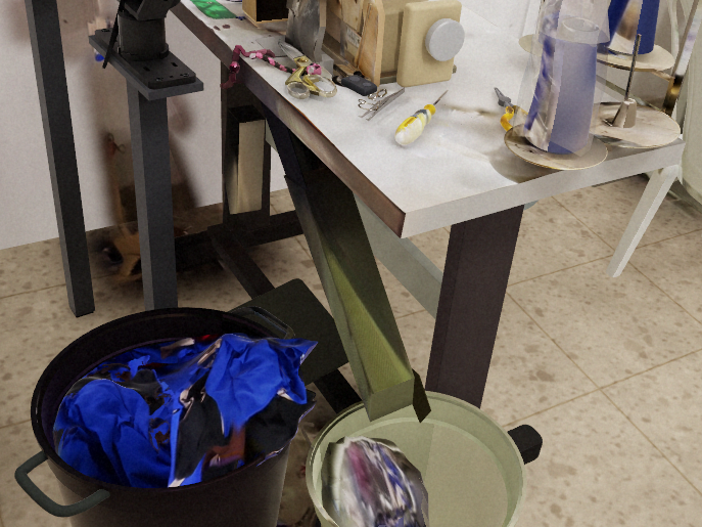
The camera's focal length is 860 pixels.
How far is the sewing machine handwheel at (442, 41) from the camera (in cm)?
124.9
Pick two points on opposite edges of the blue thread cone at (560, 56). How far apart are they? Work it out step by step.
True size ≈ 10.2 cm
Edge pixels: (530, 49), (607, 67)
Size in the image = √((607 − 530)² + (67 − 49)²) = 79 px
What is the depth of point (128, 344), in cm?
134.0
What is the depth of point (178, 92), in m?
1.19
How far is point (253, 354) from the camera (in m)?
1.24
